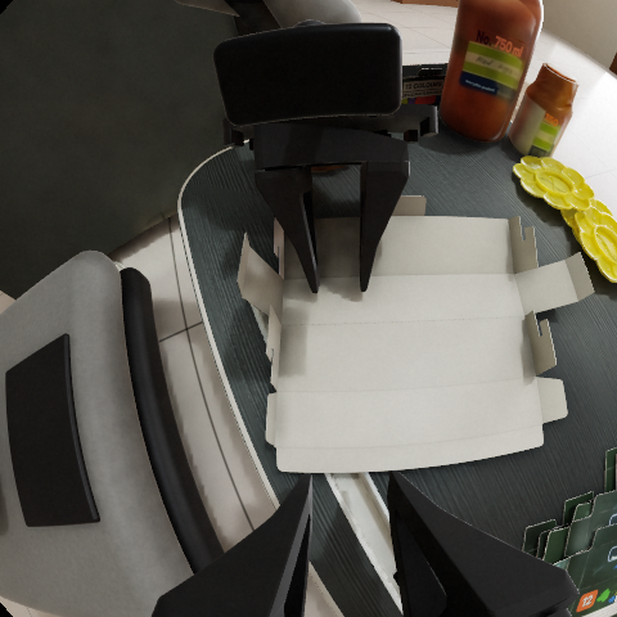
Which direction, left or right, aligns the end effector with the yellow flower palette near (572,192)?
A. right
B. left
A
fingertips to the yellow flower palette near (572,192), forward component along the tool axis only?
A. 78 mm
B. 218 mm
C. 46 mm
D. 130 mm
D
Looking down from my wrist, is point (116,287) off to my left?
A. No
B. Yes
B
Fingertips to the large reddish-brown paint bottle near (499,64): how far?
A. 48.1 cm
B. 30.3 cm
B
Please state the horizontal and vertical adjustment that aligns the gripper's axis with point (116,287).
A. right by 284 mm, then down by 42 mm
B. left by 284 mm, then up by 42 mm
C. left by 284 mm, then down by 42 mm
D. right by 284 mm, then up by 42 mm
B
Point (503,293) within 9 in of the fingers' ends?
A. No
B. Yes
B
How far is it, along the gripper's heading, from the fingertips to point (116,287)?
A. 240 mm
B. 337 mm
A
